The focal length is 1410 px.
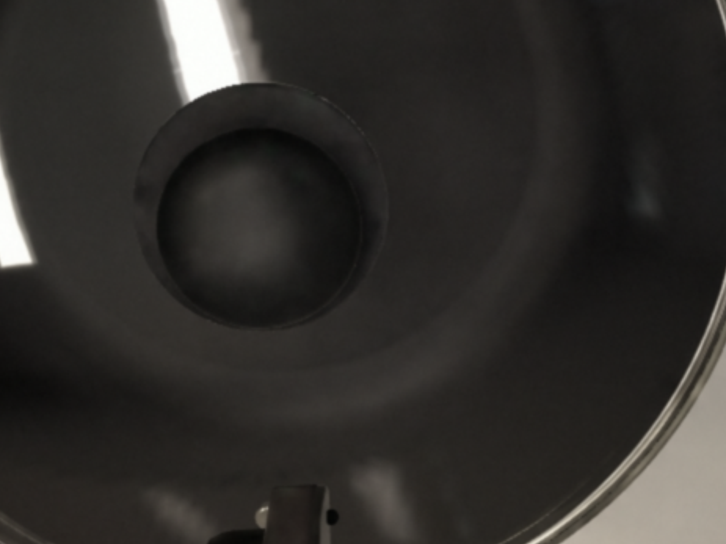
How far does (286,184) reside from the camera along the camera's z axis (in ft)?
0.99

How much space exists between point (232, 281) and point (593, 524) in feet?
0.77

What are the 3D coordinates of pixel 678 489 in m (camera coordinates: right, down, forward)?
(0.110, 0.076, 0.494)

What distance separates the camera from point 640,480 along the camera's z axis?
0.49 metres

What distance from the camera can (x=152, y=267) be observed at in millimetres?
332

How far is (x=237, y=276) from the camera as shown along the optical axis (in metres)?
0.31

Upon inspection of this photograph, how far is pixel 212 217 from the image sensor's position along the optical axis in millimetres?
303

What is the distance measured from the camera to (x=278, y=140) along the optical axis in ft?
1.00

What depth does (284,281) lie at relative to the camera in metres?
0.31

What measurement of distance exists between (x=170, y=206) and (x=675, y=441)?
0.25 metres

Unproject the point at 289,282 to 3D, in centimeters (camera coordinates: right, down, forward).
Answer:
(-1.6, 0.2, 30.7)

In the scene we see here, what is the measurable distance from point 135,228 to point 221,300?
0.112 ft

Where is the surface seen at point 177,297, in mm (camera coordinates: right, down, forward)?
(-44, 6, 335)

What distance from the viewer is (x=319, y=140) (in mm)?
320

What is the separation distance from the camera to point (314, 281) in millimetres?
309
